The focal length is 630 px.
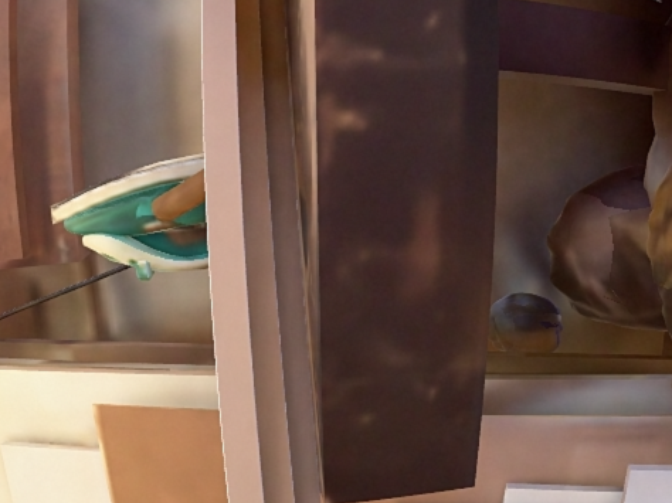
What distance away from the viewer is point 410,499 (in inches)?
28.54

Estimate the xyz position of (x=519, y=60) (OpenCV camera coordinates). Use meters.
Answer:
(0.214, -0.231, 0.701)

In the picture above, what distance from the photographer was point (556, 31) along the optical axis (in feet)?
2.31

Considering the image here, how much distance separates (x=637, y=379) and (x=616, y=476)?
12.7 centimetres

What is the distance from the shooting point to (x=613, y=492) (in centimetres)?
67.1

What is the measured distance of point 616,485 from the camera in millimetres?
696

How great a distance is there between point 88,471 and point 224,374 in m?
0.65

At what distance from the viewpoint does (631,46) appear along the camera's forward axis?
72.3cm

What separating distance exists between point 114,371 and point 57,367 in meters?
0.09

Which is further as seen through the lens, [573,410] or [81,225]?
[573,410]

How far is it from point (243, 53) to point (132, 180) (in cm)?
36.4

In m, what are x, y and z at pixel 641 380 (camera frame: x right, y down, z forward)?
(0.389, 0.154, 0.719)

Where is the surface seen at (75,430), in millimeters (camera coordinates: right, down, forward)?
(-364, 240, 795)

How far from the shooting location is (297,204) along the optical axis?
333mm

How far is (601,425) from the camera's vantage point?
684mm

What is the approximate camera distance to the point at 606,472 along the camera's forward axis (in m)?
0.69

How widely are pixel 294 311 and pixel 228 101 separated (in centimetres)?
11.4

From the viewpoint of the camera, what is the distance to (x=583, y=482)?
2.296 feet

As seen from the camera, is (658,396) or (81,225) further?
(658,396)

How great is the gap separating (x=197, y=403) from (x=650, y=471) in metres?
0.56
